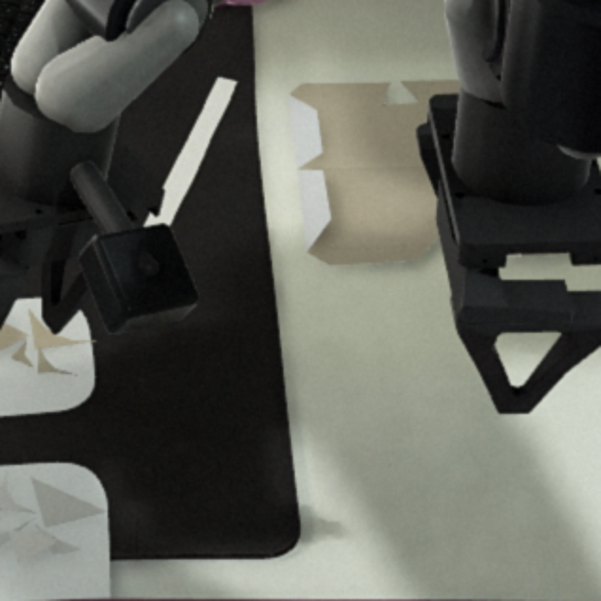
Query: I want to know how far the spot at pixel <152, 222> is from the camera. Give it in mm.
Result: ~1004 millimeters
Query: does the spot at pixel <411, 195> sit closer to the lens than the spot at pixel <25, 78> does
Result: no
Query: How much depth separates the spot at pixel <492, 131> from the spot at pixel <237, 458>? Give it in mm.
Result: ~193 millimeters
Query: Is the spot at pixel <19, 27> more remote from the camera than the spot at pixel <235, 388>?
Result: yes
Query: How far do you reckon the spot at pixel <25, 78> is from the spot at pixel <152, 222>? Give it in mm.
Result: ~232 millimeters
